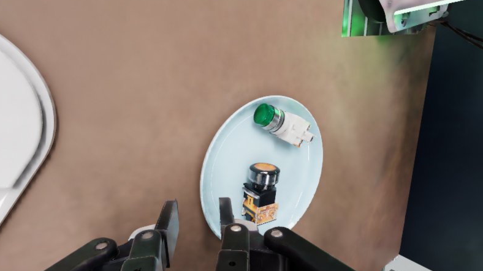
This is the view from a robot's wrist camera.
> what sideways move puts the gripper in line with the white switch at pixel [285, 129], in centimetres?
9.0 right
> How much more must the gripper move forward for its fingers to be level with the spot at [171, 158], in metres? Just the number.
0.093
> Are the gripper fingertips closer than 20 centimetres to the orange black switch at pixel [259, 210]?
yes
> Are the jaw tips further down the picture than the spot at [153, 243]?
no
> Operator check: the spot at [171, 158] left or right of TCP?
left
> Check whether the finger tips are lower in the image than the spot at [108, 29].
yes
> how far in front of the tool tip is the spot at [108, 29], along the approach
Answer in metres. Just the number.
0.071
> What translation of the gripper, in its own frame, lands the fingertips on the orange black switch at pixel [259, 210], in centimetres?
6.0 right, 5.3 down, 10.7 forward
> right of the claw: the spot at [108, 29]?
no
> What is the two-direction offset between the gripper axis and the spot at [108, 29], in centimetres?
7.0 left, 12.3 up
